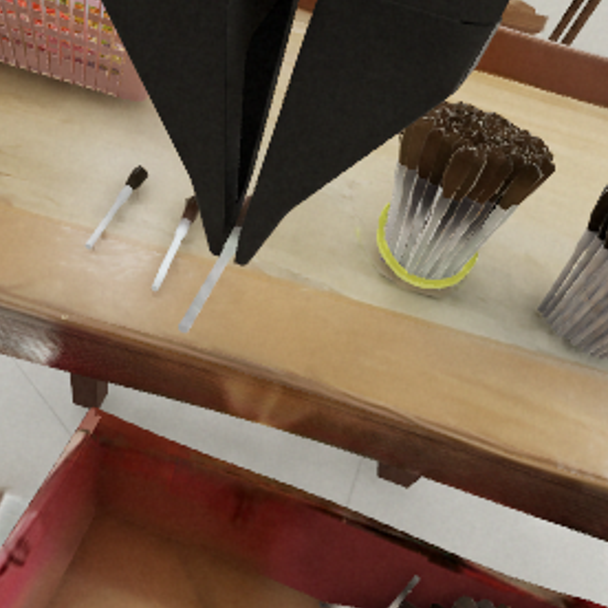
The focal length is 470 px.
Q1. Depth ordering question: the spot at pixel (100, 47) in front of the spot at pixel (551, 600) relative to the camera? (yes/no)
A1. yes

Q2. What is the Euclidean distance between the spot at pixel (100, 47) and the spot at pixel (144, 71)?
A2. 8.3 inches

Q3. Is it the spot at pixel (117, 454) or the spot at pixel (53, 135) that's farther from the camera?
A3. the spot at pixel (117, 454)

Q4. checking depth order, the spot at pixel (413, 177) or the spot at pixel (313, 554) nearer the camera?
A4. the spot at pixel (413, 177)

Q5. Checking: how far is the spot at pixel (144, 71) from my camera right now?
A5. 2.7 inches

